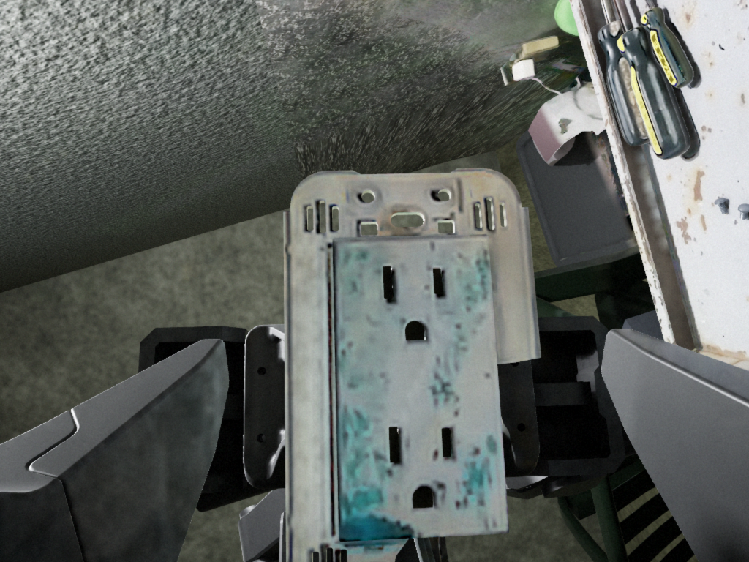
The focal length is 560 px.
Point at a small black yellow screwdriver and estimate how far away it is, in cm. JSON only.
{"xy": [678, 59], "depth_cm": 35.3}
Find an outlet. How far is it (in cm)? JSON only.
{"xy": [400, 366], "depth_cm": 13.6}
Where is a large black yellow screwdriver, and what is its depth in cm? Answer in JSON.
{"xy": [655, 106], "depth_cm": 37.4}
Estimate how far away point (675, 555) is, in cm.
78.4
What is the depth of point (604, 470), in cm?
21.6
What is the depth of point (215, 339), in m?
0.107
